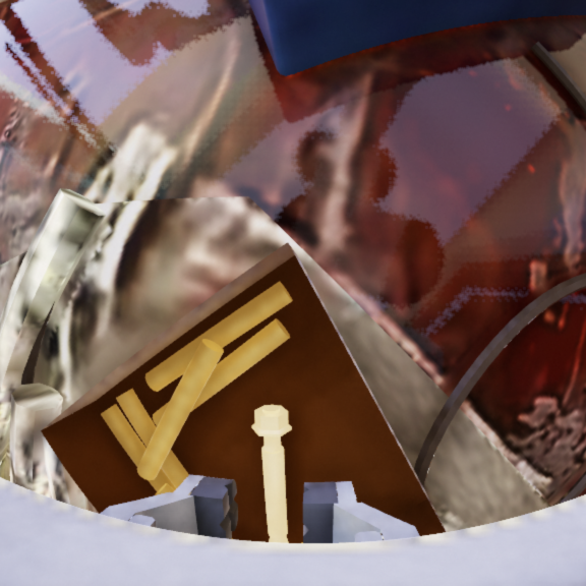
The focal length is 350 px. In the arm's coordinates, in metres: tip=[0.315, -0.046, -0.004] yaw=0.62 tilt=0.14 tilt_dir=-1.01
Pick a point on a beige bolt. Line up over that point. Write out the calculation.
Beige bolt: pixel (275, 460)
Spot straight below the gripper: (275, 477)
Error right in the picture ≈ 0.000 m
Error up in the picture ≈ 0.007 m
Picture right, in the arm's axes = (cos(yaw), sin(yaw)) = (cos(0.62), sin(0.62)) = (0.814, 0.581)
Picture up, in the arm's axes = (-sin(yaw), cos(yaw)) = (-0.581, 0.814)
Move = error right × picture right + error up × picture up = 0.000 × (0.814, 0.581) + 0.007 × (-0.581, 0.814) = (-0.004, 0.006) m
Goal = tip + move = (0.315, -0.046) + (-0.004, 0.006) = (0.311, -0.040) m
Distance to move = √((-0.004)² + 0.006²) = 0.007 m
Lined up already (within 0.02 m)? 0.007 < 0.02, so yes
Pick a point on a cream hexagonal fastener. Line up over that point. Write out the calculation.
Cream hexagonal fastener: pixel (264, 426)
Spot straight below the gripper: (275, 477)
Error right in the picture ≈ -0.003 m
Error up in the picture ≈ 0.022 m
Picture right, in the arm's axes = (cos(yaw), sin(yaw)) = (cos(0.62), sin(0.62)) = (0.814, 0.581)
Picture up, in the arm's axes = (-sin(yaw), cos(yaw)) = (-0.581, 0.814)
Move = error right × picture right + error up × picture up = -0.003 × (0.814, 0.581) + 0.022 × (-0.581, 0.814) = (-0.015, 0.016) m
Goal = tip + move = (0.315, -0.046) + (-0.015, 0.016) = (0.300, -0.030) m
Distance to move = √((-0.015)² + 0.016²) = 0.022 m
Lined up already (within 0.02 m)? 0.022 ≥ 0.02, so no
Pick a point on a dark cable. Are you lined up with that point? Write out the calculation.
Dark cable: pixel (441, 423)
Spot straight below the gripper: (275, 477)
Error right in the picture ≈ 0.063 m
Error up in the picture ≈ 0.014 m
Picture right, in the arm's axes = (cos(yaw), sin(yaw)) = (cos(0.62), sin(0.62)) = (0.814, 0.581)
Picture up, in the arm's axes = (-sin(yaw), cos(yaw)) = (-0.581, 0.814)
Move = error right × picture right + error up × picture up = 0.063 × (0.814, 0.581) + 0.014 × (-0.581, 0.814) = (0.043, 0.048) m
Goal = tip + move = (0.315, -0.046) + (0.043, 0.048) = (0.358, 0.002) m
Distance to move = √(0.043² + 0.048²) = 0.064 m
Lined up (within 0.02 m)? 0.064 ≥ 0.02, so no
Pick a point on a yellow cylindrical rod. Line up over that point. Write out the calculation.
Yellow cylindrical rod: pixel (123, 435)
Spot straight below the gripper: (275, 477)
Error right in the picture ≈ -0.060 m
Error up in the picture ≈ 0.010 m
Picture right, in the arm's axes = (cos(yaw), sin(yaw)) = (cos(0.62), sin(0.62)) = (0.814, 0.581)
Picture up, in the arm's axes = (-sin(yaw), cos(yaw)) = (-0.581, 0.814)
Move = error right × picture right + error up × picture up = -0.060 × (0.814, 0.581) + 0.010 × (-0.581, 0.814) = (-0.055, -0.027) m
Goal = tip + move = (0.315, -0.046) + (-0.055, -0.027) = (0.260, -0.073) m
Distance to move = √((-0.055)² + (-0.027)²) = 0.061 m
Lined up already (within 0.02 m)? 0.061 ≥ 0.02, so no
